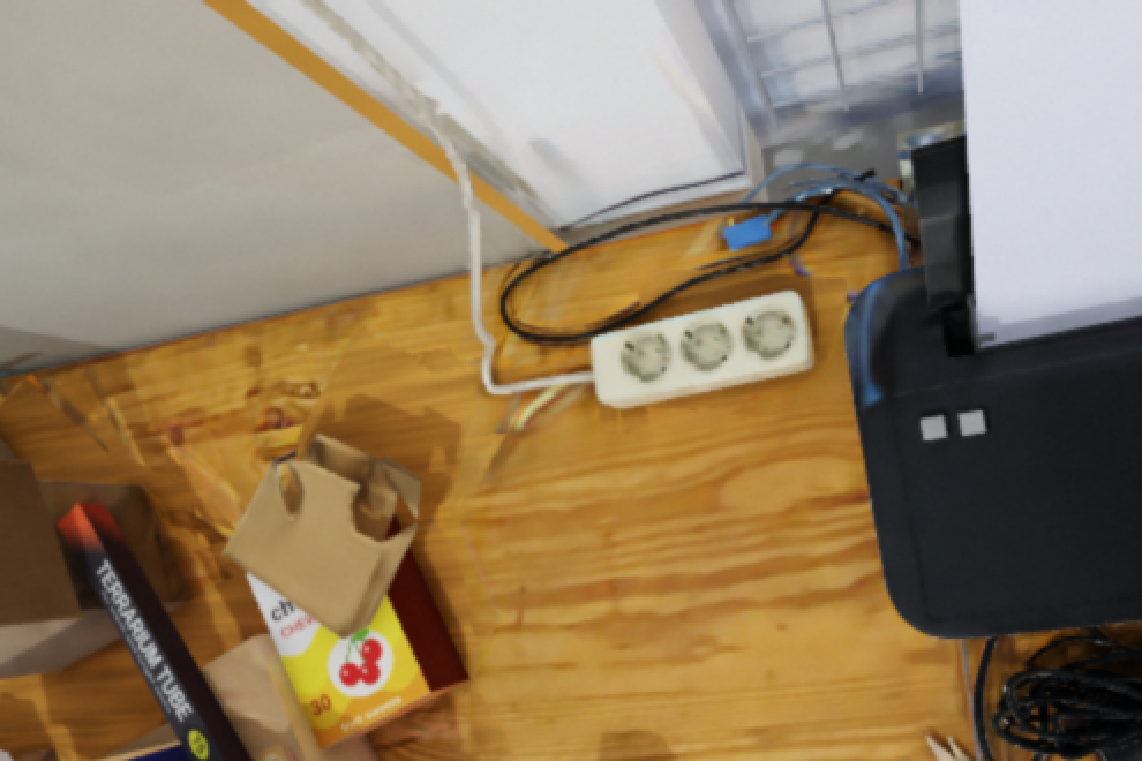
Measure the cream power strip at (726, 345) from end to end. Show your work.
Real span ~ 16.0 cm
Edges: (593, 375), (809, 327)
Span in pixels = sqrt((809 - 593)**2 + (375 - 327)**2) = 221 px
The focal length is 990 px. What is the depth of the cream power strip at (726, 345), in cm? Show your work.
Distance = focal length * real span / span in pixels = 990 * 16.0 / 221 = 71.7 cm
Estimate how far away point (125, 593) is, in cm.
78.5
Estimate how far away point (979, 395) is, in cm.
57.0
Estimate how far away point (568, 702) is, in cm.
78.0
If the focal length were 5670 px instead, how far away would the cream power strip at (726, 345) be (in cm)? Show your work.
Distance = focal length * real span / span in pixels = 5670 * 16.0 / 221 = 410.5 cm
